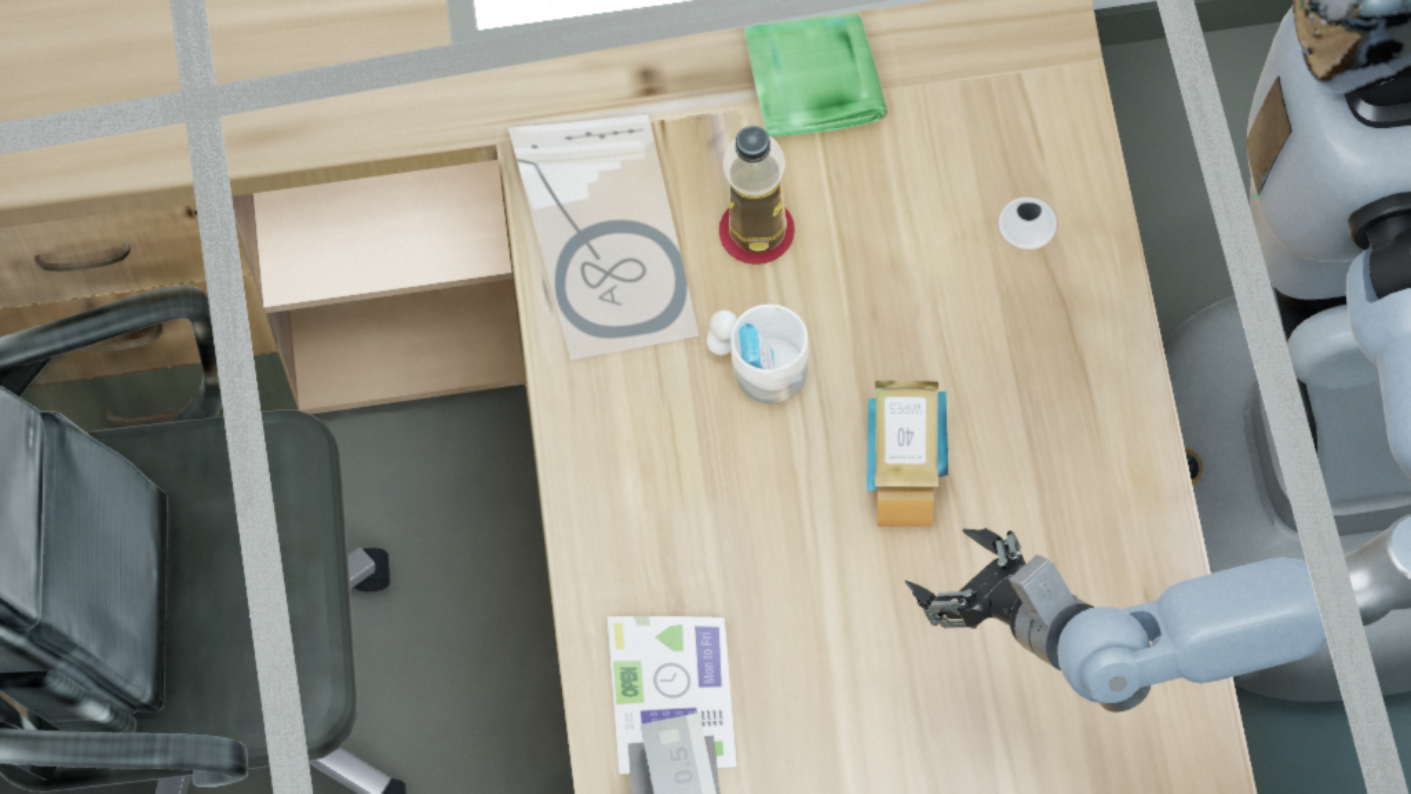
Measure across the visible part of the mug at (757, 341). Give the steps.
Real size ≈ 11.9 cm
Edges: (757, 306), (757, 402)
Size in pixels = 402 − 306 = 96 px
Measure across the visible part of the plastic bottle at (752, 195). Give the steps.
Real size ≈ 6.5 cm
Edges: (728, 196), (784, 194)
Size in pixels = √((784 − 728)² + (196 − 194)²) = 56 px
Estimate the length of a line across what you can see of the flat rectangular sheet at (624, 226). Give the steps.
Real size ≈ 16.4 cm
Edges: (540, 246), (670, 216)
Size in pixels = √((670 − 540)² + (246 − 216)²) = 133 px
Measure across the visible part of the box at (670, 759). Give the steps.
Real size ≈ 6.7 cm
Edges: (647, 764), (708, 752)
Size in pixels = √((708 − 647)² + (764 − 752)²) = 62 px
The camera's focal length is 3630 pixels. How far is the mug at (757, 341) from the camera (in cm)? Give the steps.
Distance = focal length × real size / size in pixels = 3630 × 11.9 / 96 = 450.0 cm
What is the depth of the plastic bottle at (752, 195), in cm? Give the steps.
Distance = focal length × real size / size in pixels = 3630 × 6.5 / 56 = 421.3 cm
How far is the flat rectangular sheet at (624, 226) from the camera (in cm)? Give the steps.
Distance = focal length × real size / size in pixels = 3630 × 16.4 / 133 = 447.6 cm
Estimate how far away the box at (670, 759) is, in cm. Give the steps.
Distance = focal length × real size / size in pixels = 3630 × 6.7 / 62 = 392.3 cm
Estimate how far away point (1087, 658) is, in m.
3.669
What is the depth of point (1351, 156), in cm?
386.2
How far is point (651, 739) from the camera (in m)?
3.971
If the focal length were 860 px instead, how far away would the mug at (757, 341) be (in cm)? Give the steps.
Distance = focal length × real size / size in pixels = 860 × 11.9 / 96 = 106.6 cm
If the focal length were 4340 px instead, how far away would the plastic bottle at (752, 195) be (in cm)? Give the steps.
Distance = focal length × real size / size in pixels = 4340 × 6.5 / 56 = 503.8 cm
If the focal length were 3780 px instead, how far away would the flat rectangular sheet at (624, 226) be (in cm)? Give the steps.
Distance = focal length × real size / size in pixels = 3780 × 16.4 / 133 = 466.1 cm
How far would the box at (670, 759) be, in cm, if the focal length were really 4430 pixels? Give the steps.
Distance = focal length × real size / size in pixels = 4430 × 6.7 / 62 = 478.7 cm
